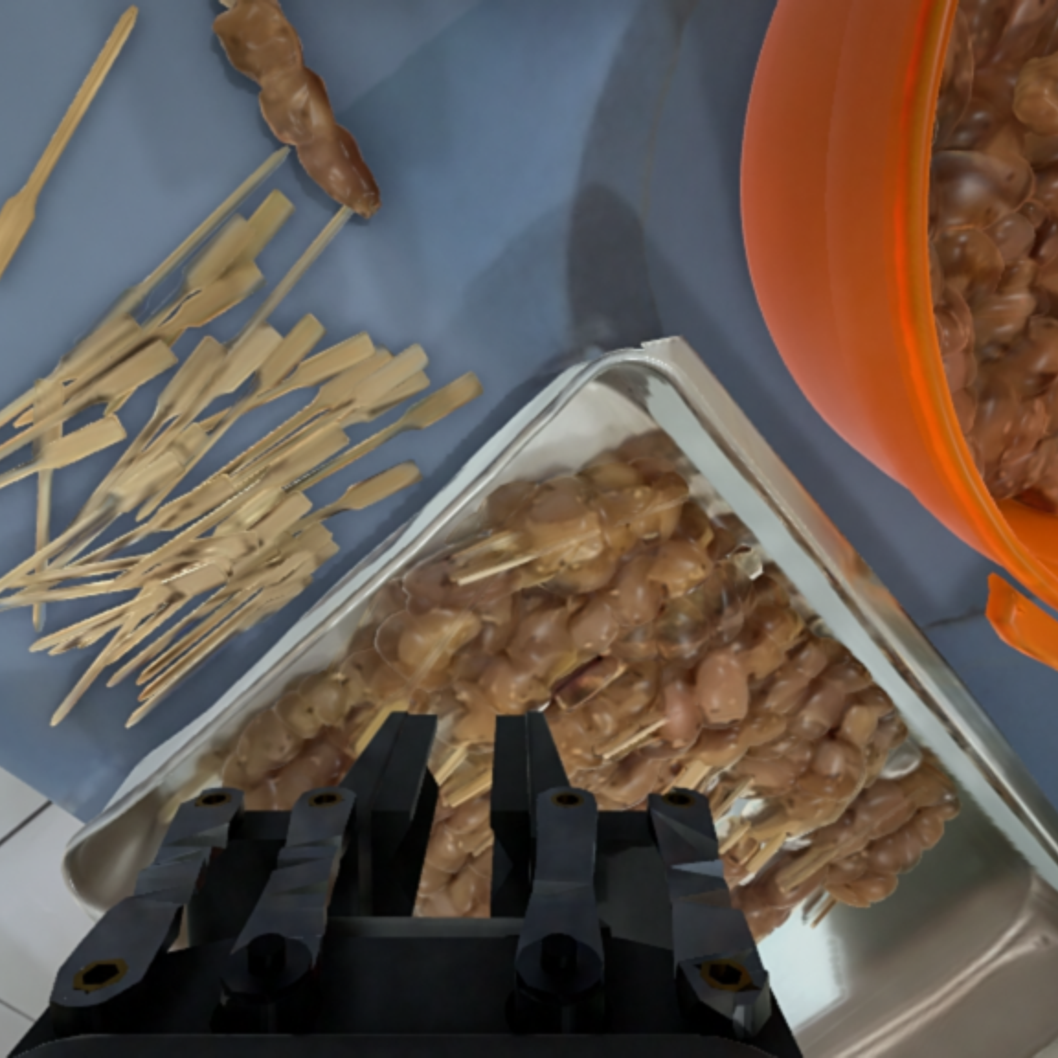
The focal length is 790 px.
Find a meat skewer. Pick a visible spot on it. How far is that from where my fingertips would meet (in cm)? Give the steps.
Where the fingertips would meet: at (466, 758), depth ≈ 20.1 cm
Meat skewer: at (303, 107), depth ≈ 25.9 cm
Ahead = object depth - fingertip depth = 25.9 - 20.1 = 5.8 cm
Right of the fingertips ≈ -5.7 cm
Down from the fingertips ≈ -19.6 cm
Distance = √(ahead² + right² + down²) = √(5.8² + (-5.7)² + (-19.6)²) = 21.2 cm
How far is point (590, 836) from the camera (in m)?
0.13
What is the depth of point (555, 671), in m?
0.33
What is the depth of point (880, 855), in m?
0.40
